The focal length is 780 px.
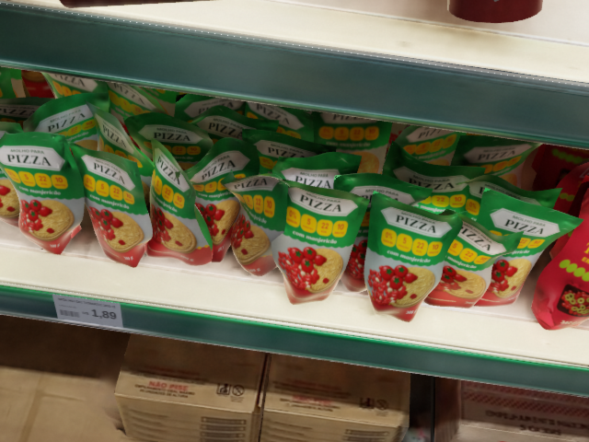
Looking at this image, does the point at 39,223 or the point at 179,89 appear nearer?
the point at 179,89

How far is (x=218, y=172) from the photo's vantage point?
88.2 cm

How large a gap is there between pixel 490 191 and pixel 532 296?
199 mm

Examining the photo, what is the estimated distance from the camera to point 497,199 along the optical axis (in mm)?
850

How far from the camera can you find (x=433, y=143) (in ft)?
3.118

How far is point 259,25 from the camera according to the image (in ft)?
2.151

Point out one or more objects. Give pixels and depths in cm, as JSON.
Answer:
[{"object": "green sauce pouch", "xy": [465, 255], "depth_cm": 86.9}]

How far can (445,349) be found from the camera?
938 millimetres

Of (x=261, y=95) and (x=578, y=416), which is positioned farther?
(x=578, y=416)

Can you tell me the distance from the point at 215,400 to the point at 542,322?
0.695 metres

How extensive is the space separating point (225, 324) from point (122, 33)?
16.14 inches

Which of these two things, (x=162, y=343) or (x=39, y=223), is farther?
(x=162, y=343)

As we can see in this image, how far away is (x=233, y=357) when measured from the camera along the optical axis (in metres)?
1.488

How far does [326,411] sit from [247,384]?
0.508 ft

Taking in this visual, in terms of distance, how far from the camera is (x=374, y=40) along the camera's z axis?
2.152ft

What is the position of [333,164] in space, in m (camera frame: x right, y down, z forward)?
(0.043, -0.062, 0.861)

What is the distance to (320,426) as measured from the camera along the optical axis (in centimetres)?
147.9

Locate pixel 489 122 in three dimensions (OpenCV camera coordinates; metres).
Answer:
(0.173, -0.087, 0.694)
